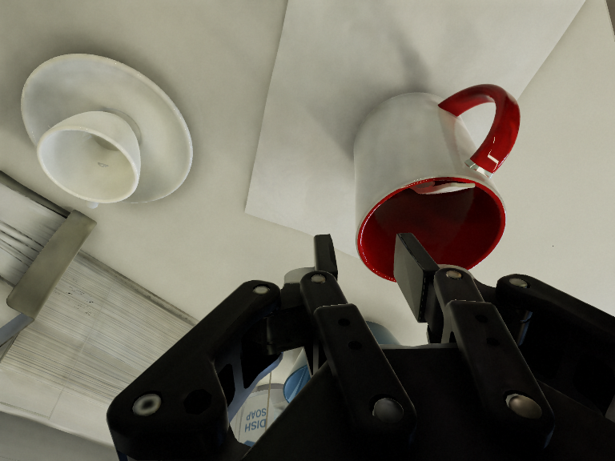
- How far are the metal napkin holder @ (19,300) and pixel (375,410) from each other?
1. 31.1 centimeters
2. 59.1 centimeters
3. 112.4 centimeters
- 1. 31.1 centimeters
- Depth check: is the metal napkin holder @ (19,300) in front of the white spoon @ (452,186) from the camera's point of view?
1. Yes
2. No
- 2. No
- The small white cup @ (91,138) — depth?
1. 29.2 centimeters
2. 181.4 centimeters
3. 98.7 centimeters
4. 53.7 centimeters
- 1. 29.2 centimeters
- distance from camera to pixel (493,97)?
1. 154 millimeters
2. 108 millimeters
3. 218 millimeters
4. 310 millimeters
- 3. 218 millimeters
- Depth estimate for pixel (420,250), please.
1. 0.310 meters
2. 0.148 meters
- 2. 0.148 meters
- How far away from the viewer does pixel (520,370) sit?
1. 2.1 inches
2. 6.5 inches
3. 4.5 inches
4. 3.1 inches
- 4. 3.1 inches
